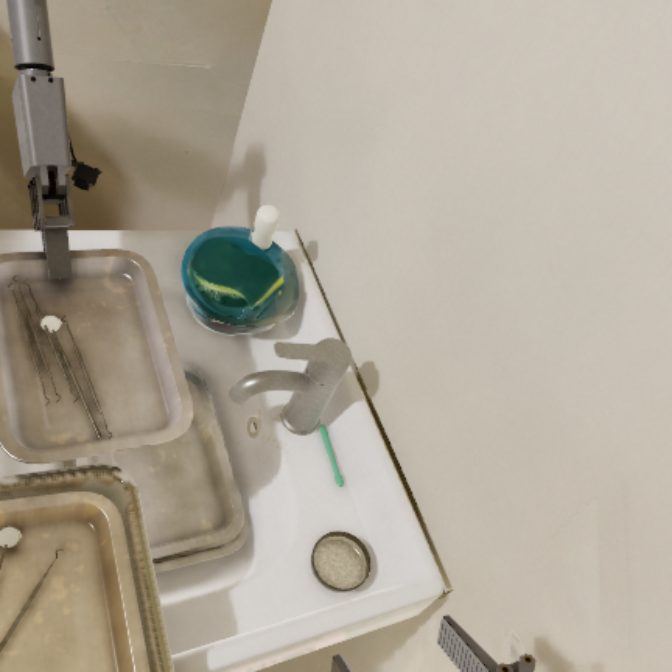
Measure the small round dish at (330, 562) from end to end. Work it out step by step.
True size ≈ 7.2 cm
Endpoints: (340, 532), (340, 592)
Size in the image = 592 − 532 = 60 px
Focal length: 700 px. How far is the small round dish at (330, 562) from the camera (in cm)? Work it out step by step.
Depth = focal length × true size / size in the image = 700 × 7.2 / 60 = 84.0 cm
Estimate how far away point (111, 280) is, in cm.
83.1
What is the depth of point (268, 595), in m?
0.805
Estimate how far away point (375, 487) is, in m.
0.905
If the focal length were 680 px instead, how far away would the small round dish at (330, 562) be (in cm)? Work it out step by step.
Depth = focal length × true size / size in the image = 680 × 7.2 / 60 = 81.6 cm
